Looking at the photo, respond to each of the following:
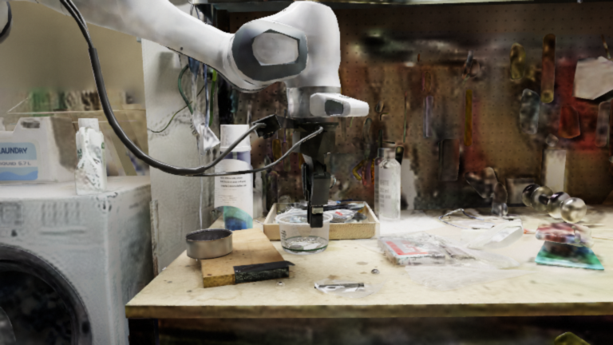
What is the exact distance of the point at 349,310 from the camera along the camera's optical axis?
0.549 meters

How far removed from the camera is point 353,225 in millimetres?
851

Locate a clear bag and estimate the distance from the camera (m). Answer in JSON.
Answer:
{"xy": [464, 254], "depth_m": 0.691}

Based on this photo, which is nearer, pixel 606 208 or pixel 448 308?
pixel 448 308

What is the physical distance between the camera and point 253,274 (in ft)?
2.078

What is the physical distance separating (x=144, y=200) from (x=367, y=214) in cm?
82.7

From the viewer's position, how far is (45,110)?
2045mm

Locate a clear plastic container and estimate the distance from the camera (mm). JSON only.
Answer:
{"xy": [290, 229], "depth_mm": 758}

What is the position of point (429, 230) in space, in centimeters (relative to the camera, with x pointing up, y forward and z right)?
(-13.5, 91.7, 28.8)

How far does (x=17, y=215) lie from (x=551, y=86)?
153.6cm

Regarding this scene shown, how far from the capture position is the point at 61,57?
201.1 centimetres

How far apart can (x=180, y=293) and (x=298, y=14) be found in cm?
45.7

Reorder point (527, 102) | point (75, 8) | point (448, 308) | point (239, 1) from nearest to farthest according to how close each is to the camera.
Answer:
point (75, 8) < point (448, 308) < point (239, 1) < point (527, 102)

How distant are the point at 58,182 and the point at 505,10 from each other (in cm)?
168.7

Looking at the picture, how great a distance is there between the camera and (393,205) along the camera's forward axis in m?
0.993

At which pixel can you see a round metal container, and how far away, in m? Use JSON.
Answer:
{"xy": [202, 243], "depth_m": 0.686}

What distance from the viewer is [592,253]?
0.696m

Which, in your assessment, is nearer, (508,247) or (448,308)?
(448,308)

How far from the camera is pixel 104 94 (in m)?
0.462

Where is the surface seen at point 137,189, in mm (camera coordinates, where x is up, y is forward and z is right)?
(-59, 1346, -578)
